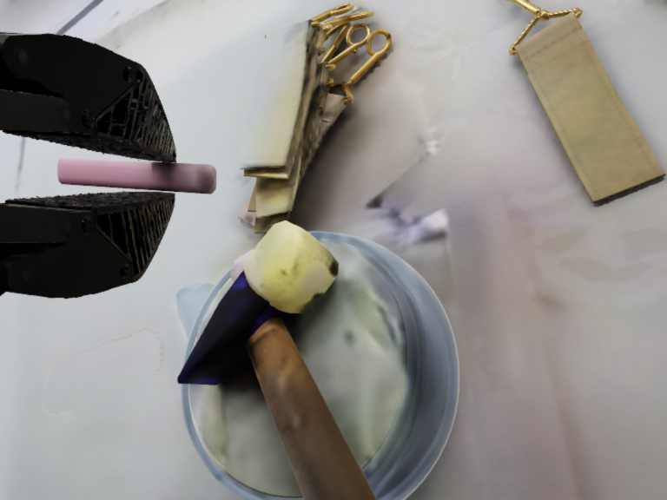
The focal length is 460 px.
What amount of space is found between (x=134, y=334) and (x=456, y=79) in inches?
11.22

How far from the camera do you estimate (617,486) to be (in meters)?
0.193

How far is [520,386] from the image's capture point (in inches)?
8.69

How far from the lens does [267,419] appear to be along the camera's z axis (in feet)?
0.709

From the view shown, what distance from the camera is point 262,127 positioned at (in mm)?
284

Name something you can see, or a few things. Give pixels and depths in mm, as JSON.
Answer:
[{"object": "pink stick", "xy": [155, 176], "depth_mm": 192}, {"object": "bundled tan strap", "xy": [270, 121], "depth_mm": 283}, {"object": "brown handled hammer", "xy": [316, 460], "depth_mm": 179}]

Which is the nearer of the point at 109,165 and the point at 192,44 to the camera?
the point at 109,165

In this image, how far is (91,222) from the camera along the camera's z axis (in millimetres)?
126

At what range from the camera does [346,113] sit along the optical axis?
0.322 meters

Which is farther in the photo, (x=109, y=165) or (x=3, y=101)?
(x=109, y=165)

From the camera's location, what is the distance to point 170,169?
18.9 centimetres

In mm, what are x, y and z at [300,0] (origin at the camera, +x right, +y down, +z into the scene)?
(-28, -208, 383)

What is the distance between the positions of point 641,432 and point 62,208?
235 millimetres

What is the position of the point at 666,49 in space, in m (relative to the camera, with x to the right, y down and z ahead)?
(0.177, -0.107, 0.245)

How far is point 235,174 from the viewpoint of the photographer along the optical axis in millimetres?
348

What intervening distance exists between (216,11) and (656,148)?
37.5 centimetres

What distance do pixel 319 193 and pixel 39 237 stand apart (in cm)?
21.2
